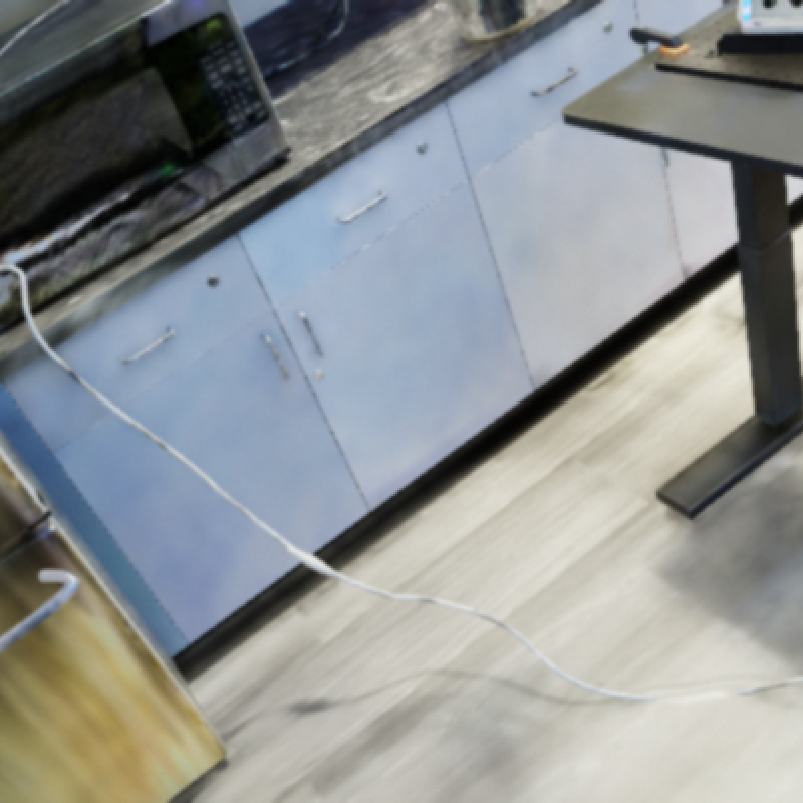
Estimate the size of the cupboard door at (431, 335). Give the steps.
Actual span ≈ 48.3 cm
Opposite edges: (321, 409), (503, 289)
Span in the image = √((503 − 321)² + (409 − 289)²) = 218 px
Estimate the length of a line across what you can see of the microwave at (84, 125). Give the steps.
Actual span ≈ 46.0 cm
Opposite edges: (27, 30), (151, 236)
Span in the image = √((151 − 27)² + (236 − 30)²) = 240 px
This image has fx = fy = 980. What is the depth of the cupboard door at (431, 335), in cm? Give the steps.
Depth = focal length × actual span / span in the image = 980 × 48.3 / 218 = 217.1 cm
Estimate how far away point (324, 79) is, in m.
2.08
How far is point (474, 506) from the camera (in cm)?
219.8
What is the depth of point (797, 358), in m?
1.92
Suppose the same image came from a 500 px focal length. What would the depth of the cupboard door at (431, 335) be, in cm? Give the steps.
Depth = focal length × actual span / span in the image = 500 × 48.3 / 218 = 110.8 cm
